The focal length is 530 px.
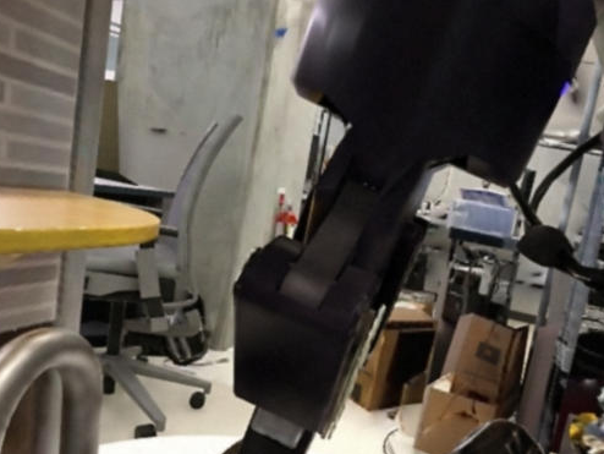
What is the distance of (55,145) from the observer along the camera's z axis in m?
0.405

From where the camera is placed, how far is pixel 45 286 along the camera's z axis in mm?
415

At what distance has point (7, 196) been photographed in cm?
31.9

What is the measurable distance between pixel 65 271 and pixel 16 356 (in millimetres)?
199

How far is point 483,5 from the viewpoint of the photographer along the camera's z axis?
0.389 ft

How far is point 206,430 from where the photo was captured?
1786 mm

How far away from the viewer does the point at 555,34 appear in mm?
123

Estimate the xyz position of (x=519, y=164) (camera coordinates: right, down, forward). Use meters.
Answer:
(0.059, -0.016, 0.137)

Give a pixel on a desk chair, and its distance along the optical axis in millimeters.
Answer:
(152, 272), 1648 millimeters

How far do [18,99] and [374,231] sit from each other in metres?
0.321

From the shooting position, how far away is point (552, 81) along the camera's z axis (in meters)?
0.130

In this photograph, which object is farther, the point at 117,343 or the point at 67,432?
the point at 117,343

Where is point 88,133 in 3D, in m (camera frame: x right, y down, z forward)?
(-0.148, -0.063, 0.423)

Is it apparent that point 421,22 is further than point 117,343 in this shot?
No

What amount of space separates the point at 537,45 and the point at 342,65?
47 mm

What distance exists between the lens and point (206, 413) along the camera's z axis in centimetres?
191.9

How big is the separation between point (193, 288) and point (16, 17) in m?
1.438
